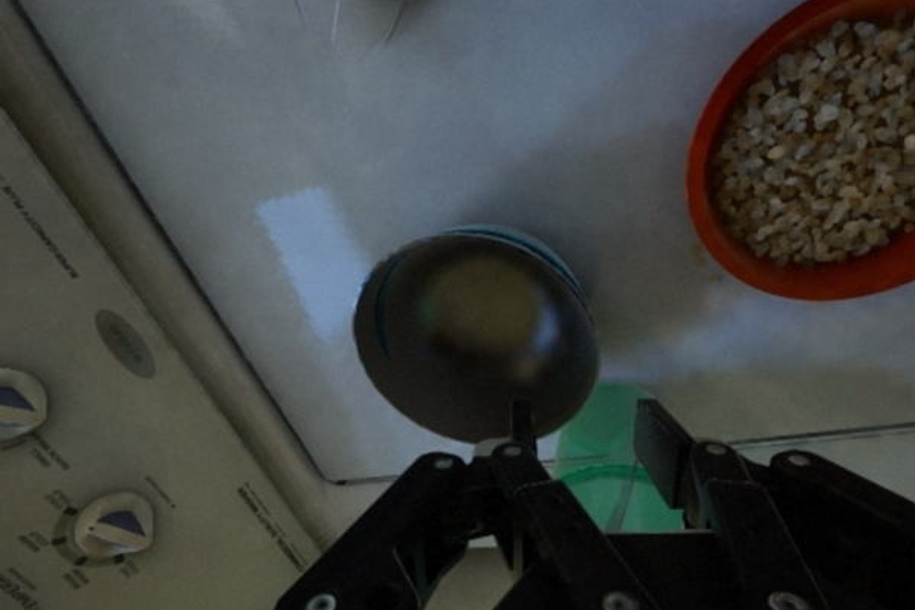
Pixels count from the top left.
Looking through the wrist camera, the vertical separation between the gripper's forward line and the oats is 4.0 in up.
Getting the TCP in line with the steel bowl near [491, 334] takes 1.4 in to the left and 0.3 in up.
For the fingertips to be even with the spot at pixel [903, 262], the arm must advance 1.4 in.
Relative to the jaws and in their own frame, the small washer knob near [121, 517] is 10.4 in to the left, 4.1 in down and 3.2 in forward.
Relative to the jaws and in their own frame, the spot at pixel [908, 17] is 4.3 in to the right, 5.5 in up and 1.2 in forward.
Along where the gripper points, the separation between its tips and the oats is 1.5 in.
The alignment correction needed for the spot at pixel [298, 75] in the gripper's frame is 5.0 in to the left and 5.4 in up.
From the hand's current position, the oats are to the right.
